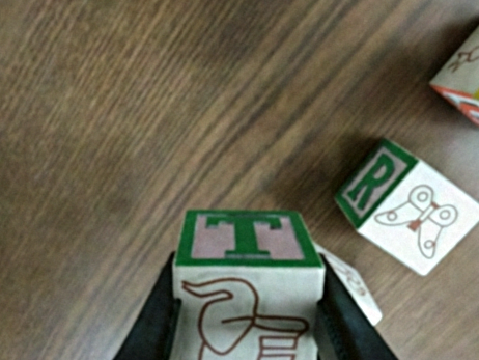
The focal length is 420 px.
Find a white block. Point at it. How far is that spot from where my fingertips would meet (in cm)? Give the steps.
Where the fingertips would meet: at (242, 272), depth ≈ 10.2 cm
White block: at (257, 336), depth ≈ 8.5 cm
Ahead = object depth − fingertip depth = 8.5 − 10.2 = -1.7 cm
Right of the fingertips ≈ 0.2 cm
Down from the fingertips ≈ 0.9 cm
Total distance = √(ahead² + right² + down²) = √((-1.7)² + 0.2² + 0.9²) = 1.9 cm
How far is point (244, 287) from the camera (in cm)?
8.2
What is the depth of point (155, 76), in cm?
15.0
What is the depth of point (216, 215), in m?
0.11
